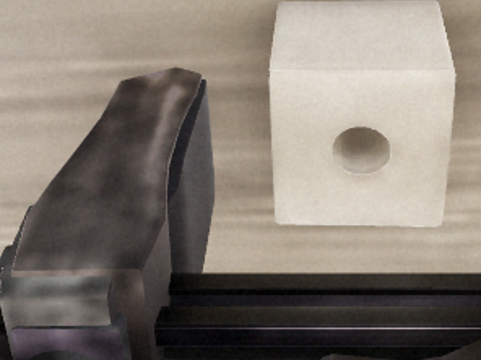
gripper opening for the square block:
2.9 centimeters.
